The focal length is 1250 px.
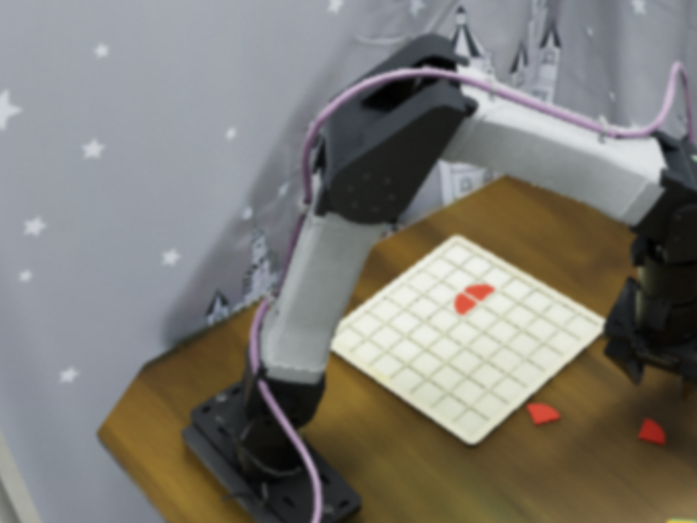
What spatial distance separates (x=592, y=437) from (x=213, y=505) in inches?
14.71

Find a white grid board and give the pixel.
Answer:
(479, 346)

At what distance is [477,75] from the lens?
3.013 feet

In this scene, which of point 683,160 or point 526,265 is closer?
point 683,160

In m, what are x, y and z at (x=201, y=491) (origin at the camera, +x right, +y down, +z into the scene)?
(-0.142, 0.222, 1.212)

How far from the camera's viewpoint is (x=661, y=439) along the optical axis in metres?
1.202

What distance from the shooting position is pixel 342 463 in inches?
48.07

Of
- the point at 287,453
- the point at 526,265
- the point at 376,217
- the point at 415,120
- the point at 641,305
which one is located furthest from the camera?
the point at 526,265

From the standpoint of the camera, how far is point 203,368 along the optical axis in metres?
1.329

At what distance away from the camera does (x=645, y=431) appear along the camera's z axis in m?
1.211

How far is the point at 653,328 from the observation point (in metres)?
1.055

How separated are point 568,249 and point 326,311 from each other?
0.471m

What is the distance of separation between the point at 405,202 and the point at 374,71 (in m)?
0.104

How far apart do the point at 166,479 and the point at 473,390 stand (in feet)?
1.043

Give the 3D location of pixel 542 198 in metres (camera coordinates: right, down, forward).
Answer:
(0.230, -0.074, 1.478)

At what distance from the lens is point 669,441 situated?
3.951 ft

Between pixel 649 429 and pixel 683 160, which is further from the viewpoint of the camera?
pixel 649 429

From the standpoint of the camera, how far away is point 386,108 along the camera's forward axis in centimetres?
94.5
